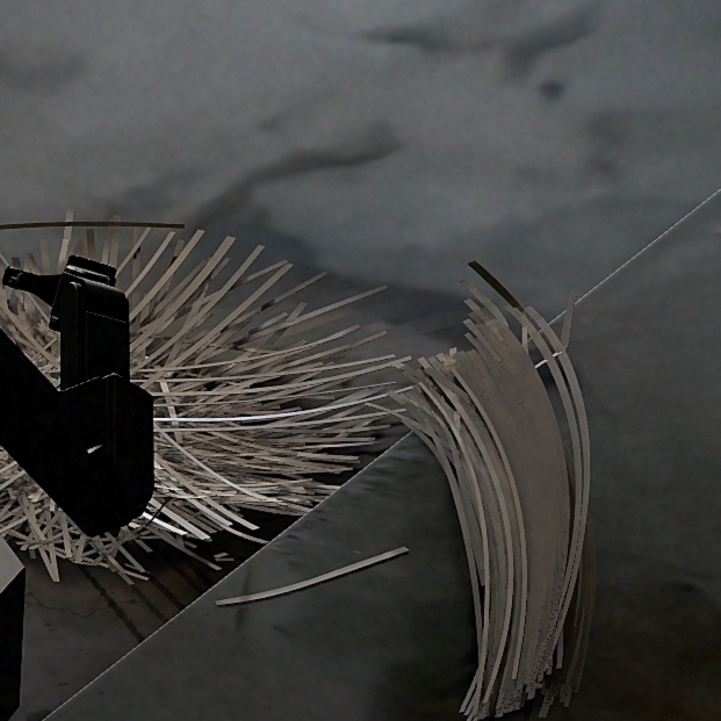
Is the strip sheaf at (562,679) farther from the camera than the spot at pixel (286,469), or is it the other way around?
Farther: the spot at pixel (286,469)

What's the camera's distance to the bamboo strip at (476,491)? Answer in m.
Around 4.37 m.

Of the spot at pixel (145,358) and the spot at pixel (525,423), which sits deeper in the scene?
Probably the spot at pixel (145,358).

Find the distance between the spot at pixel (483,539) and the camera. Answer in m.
Depth: 4.27 m.

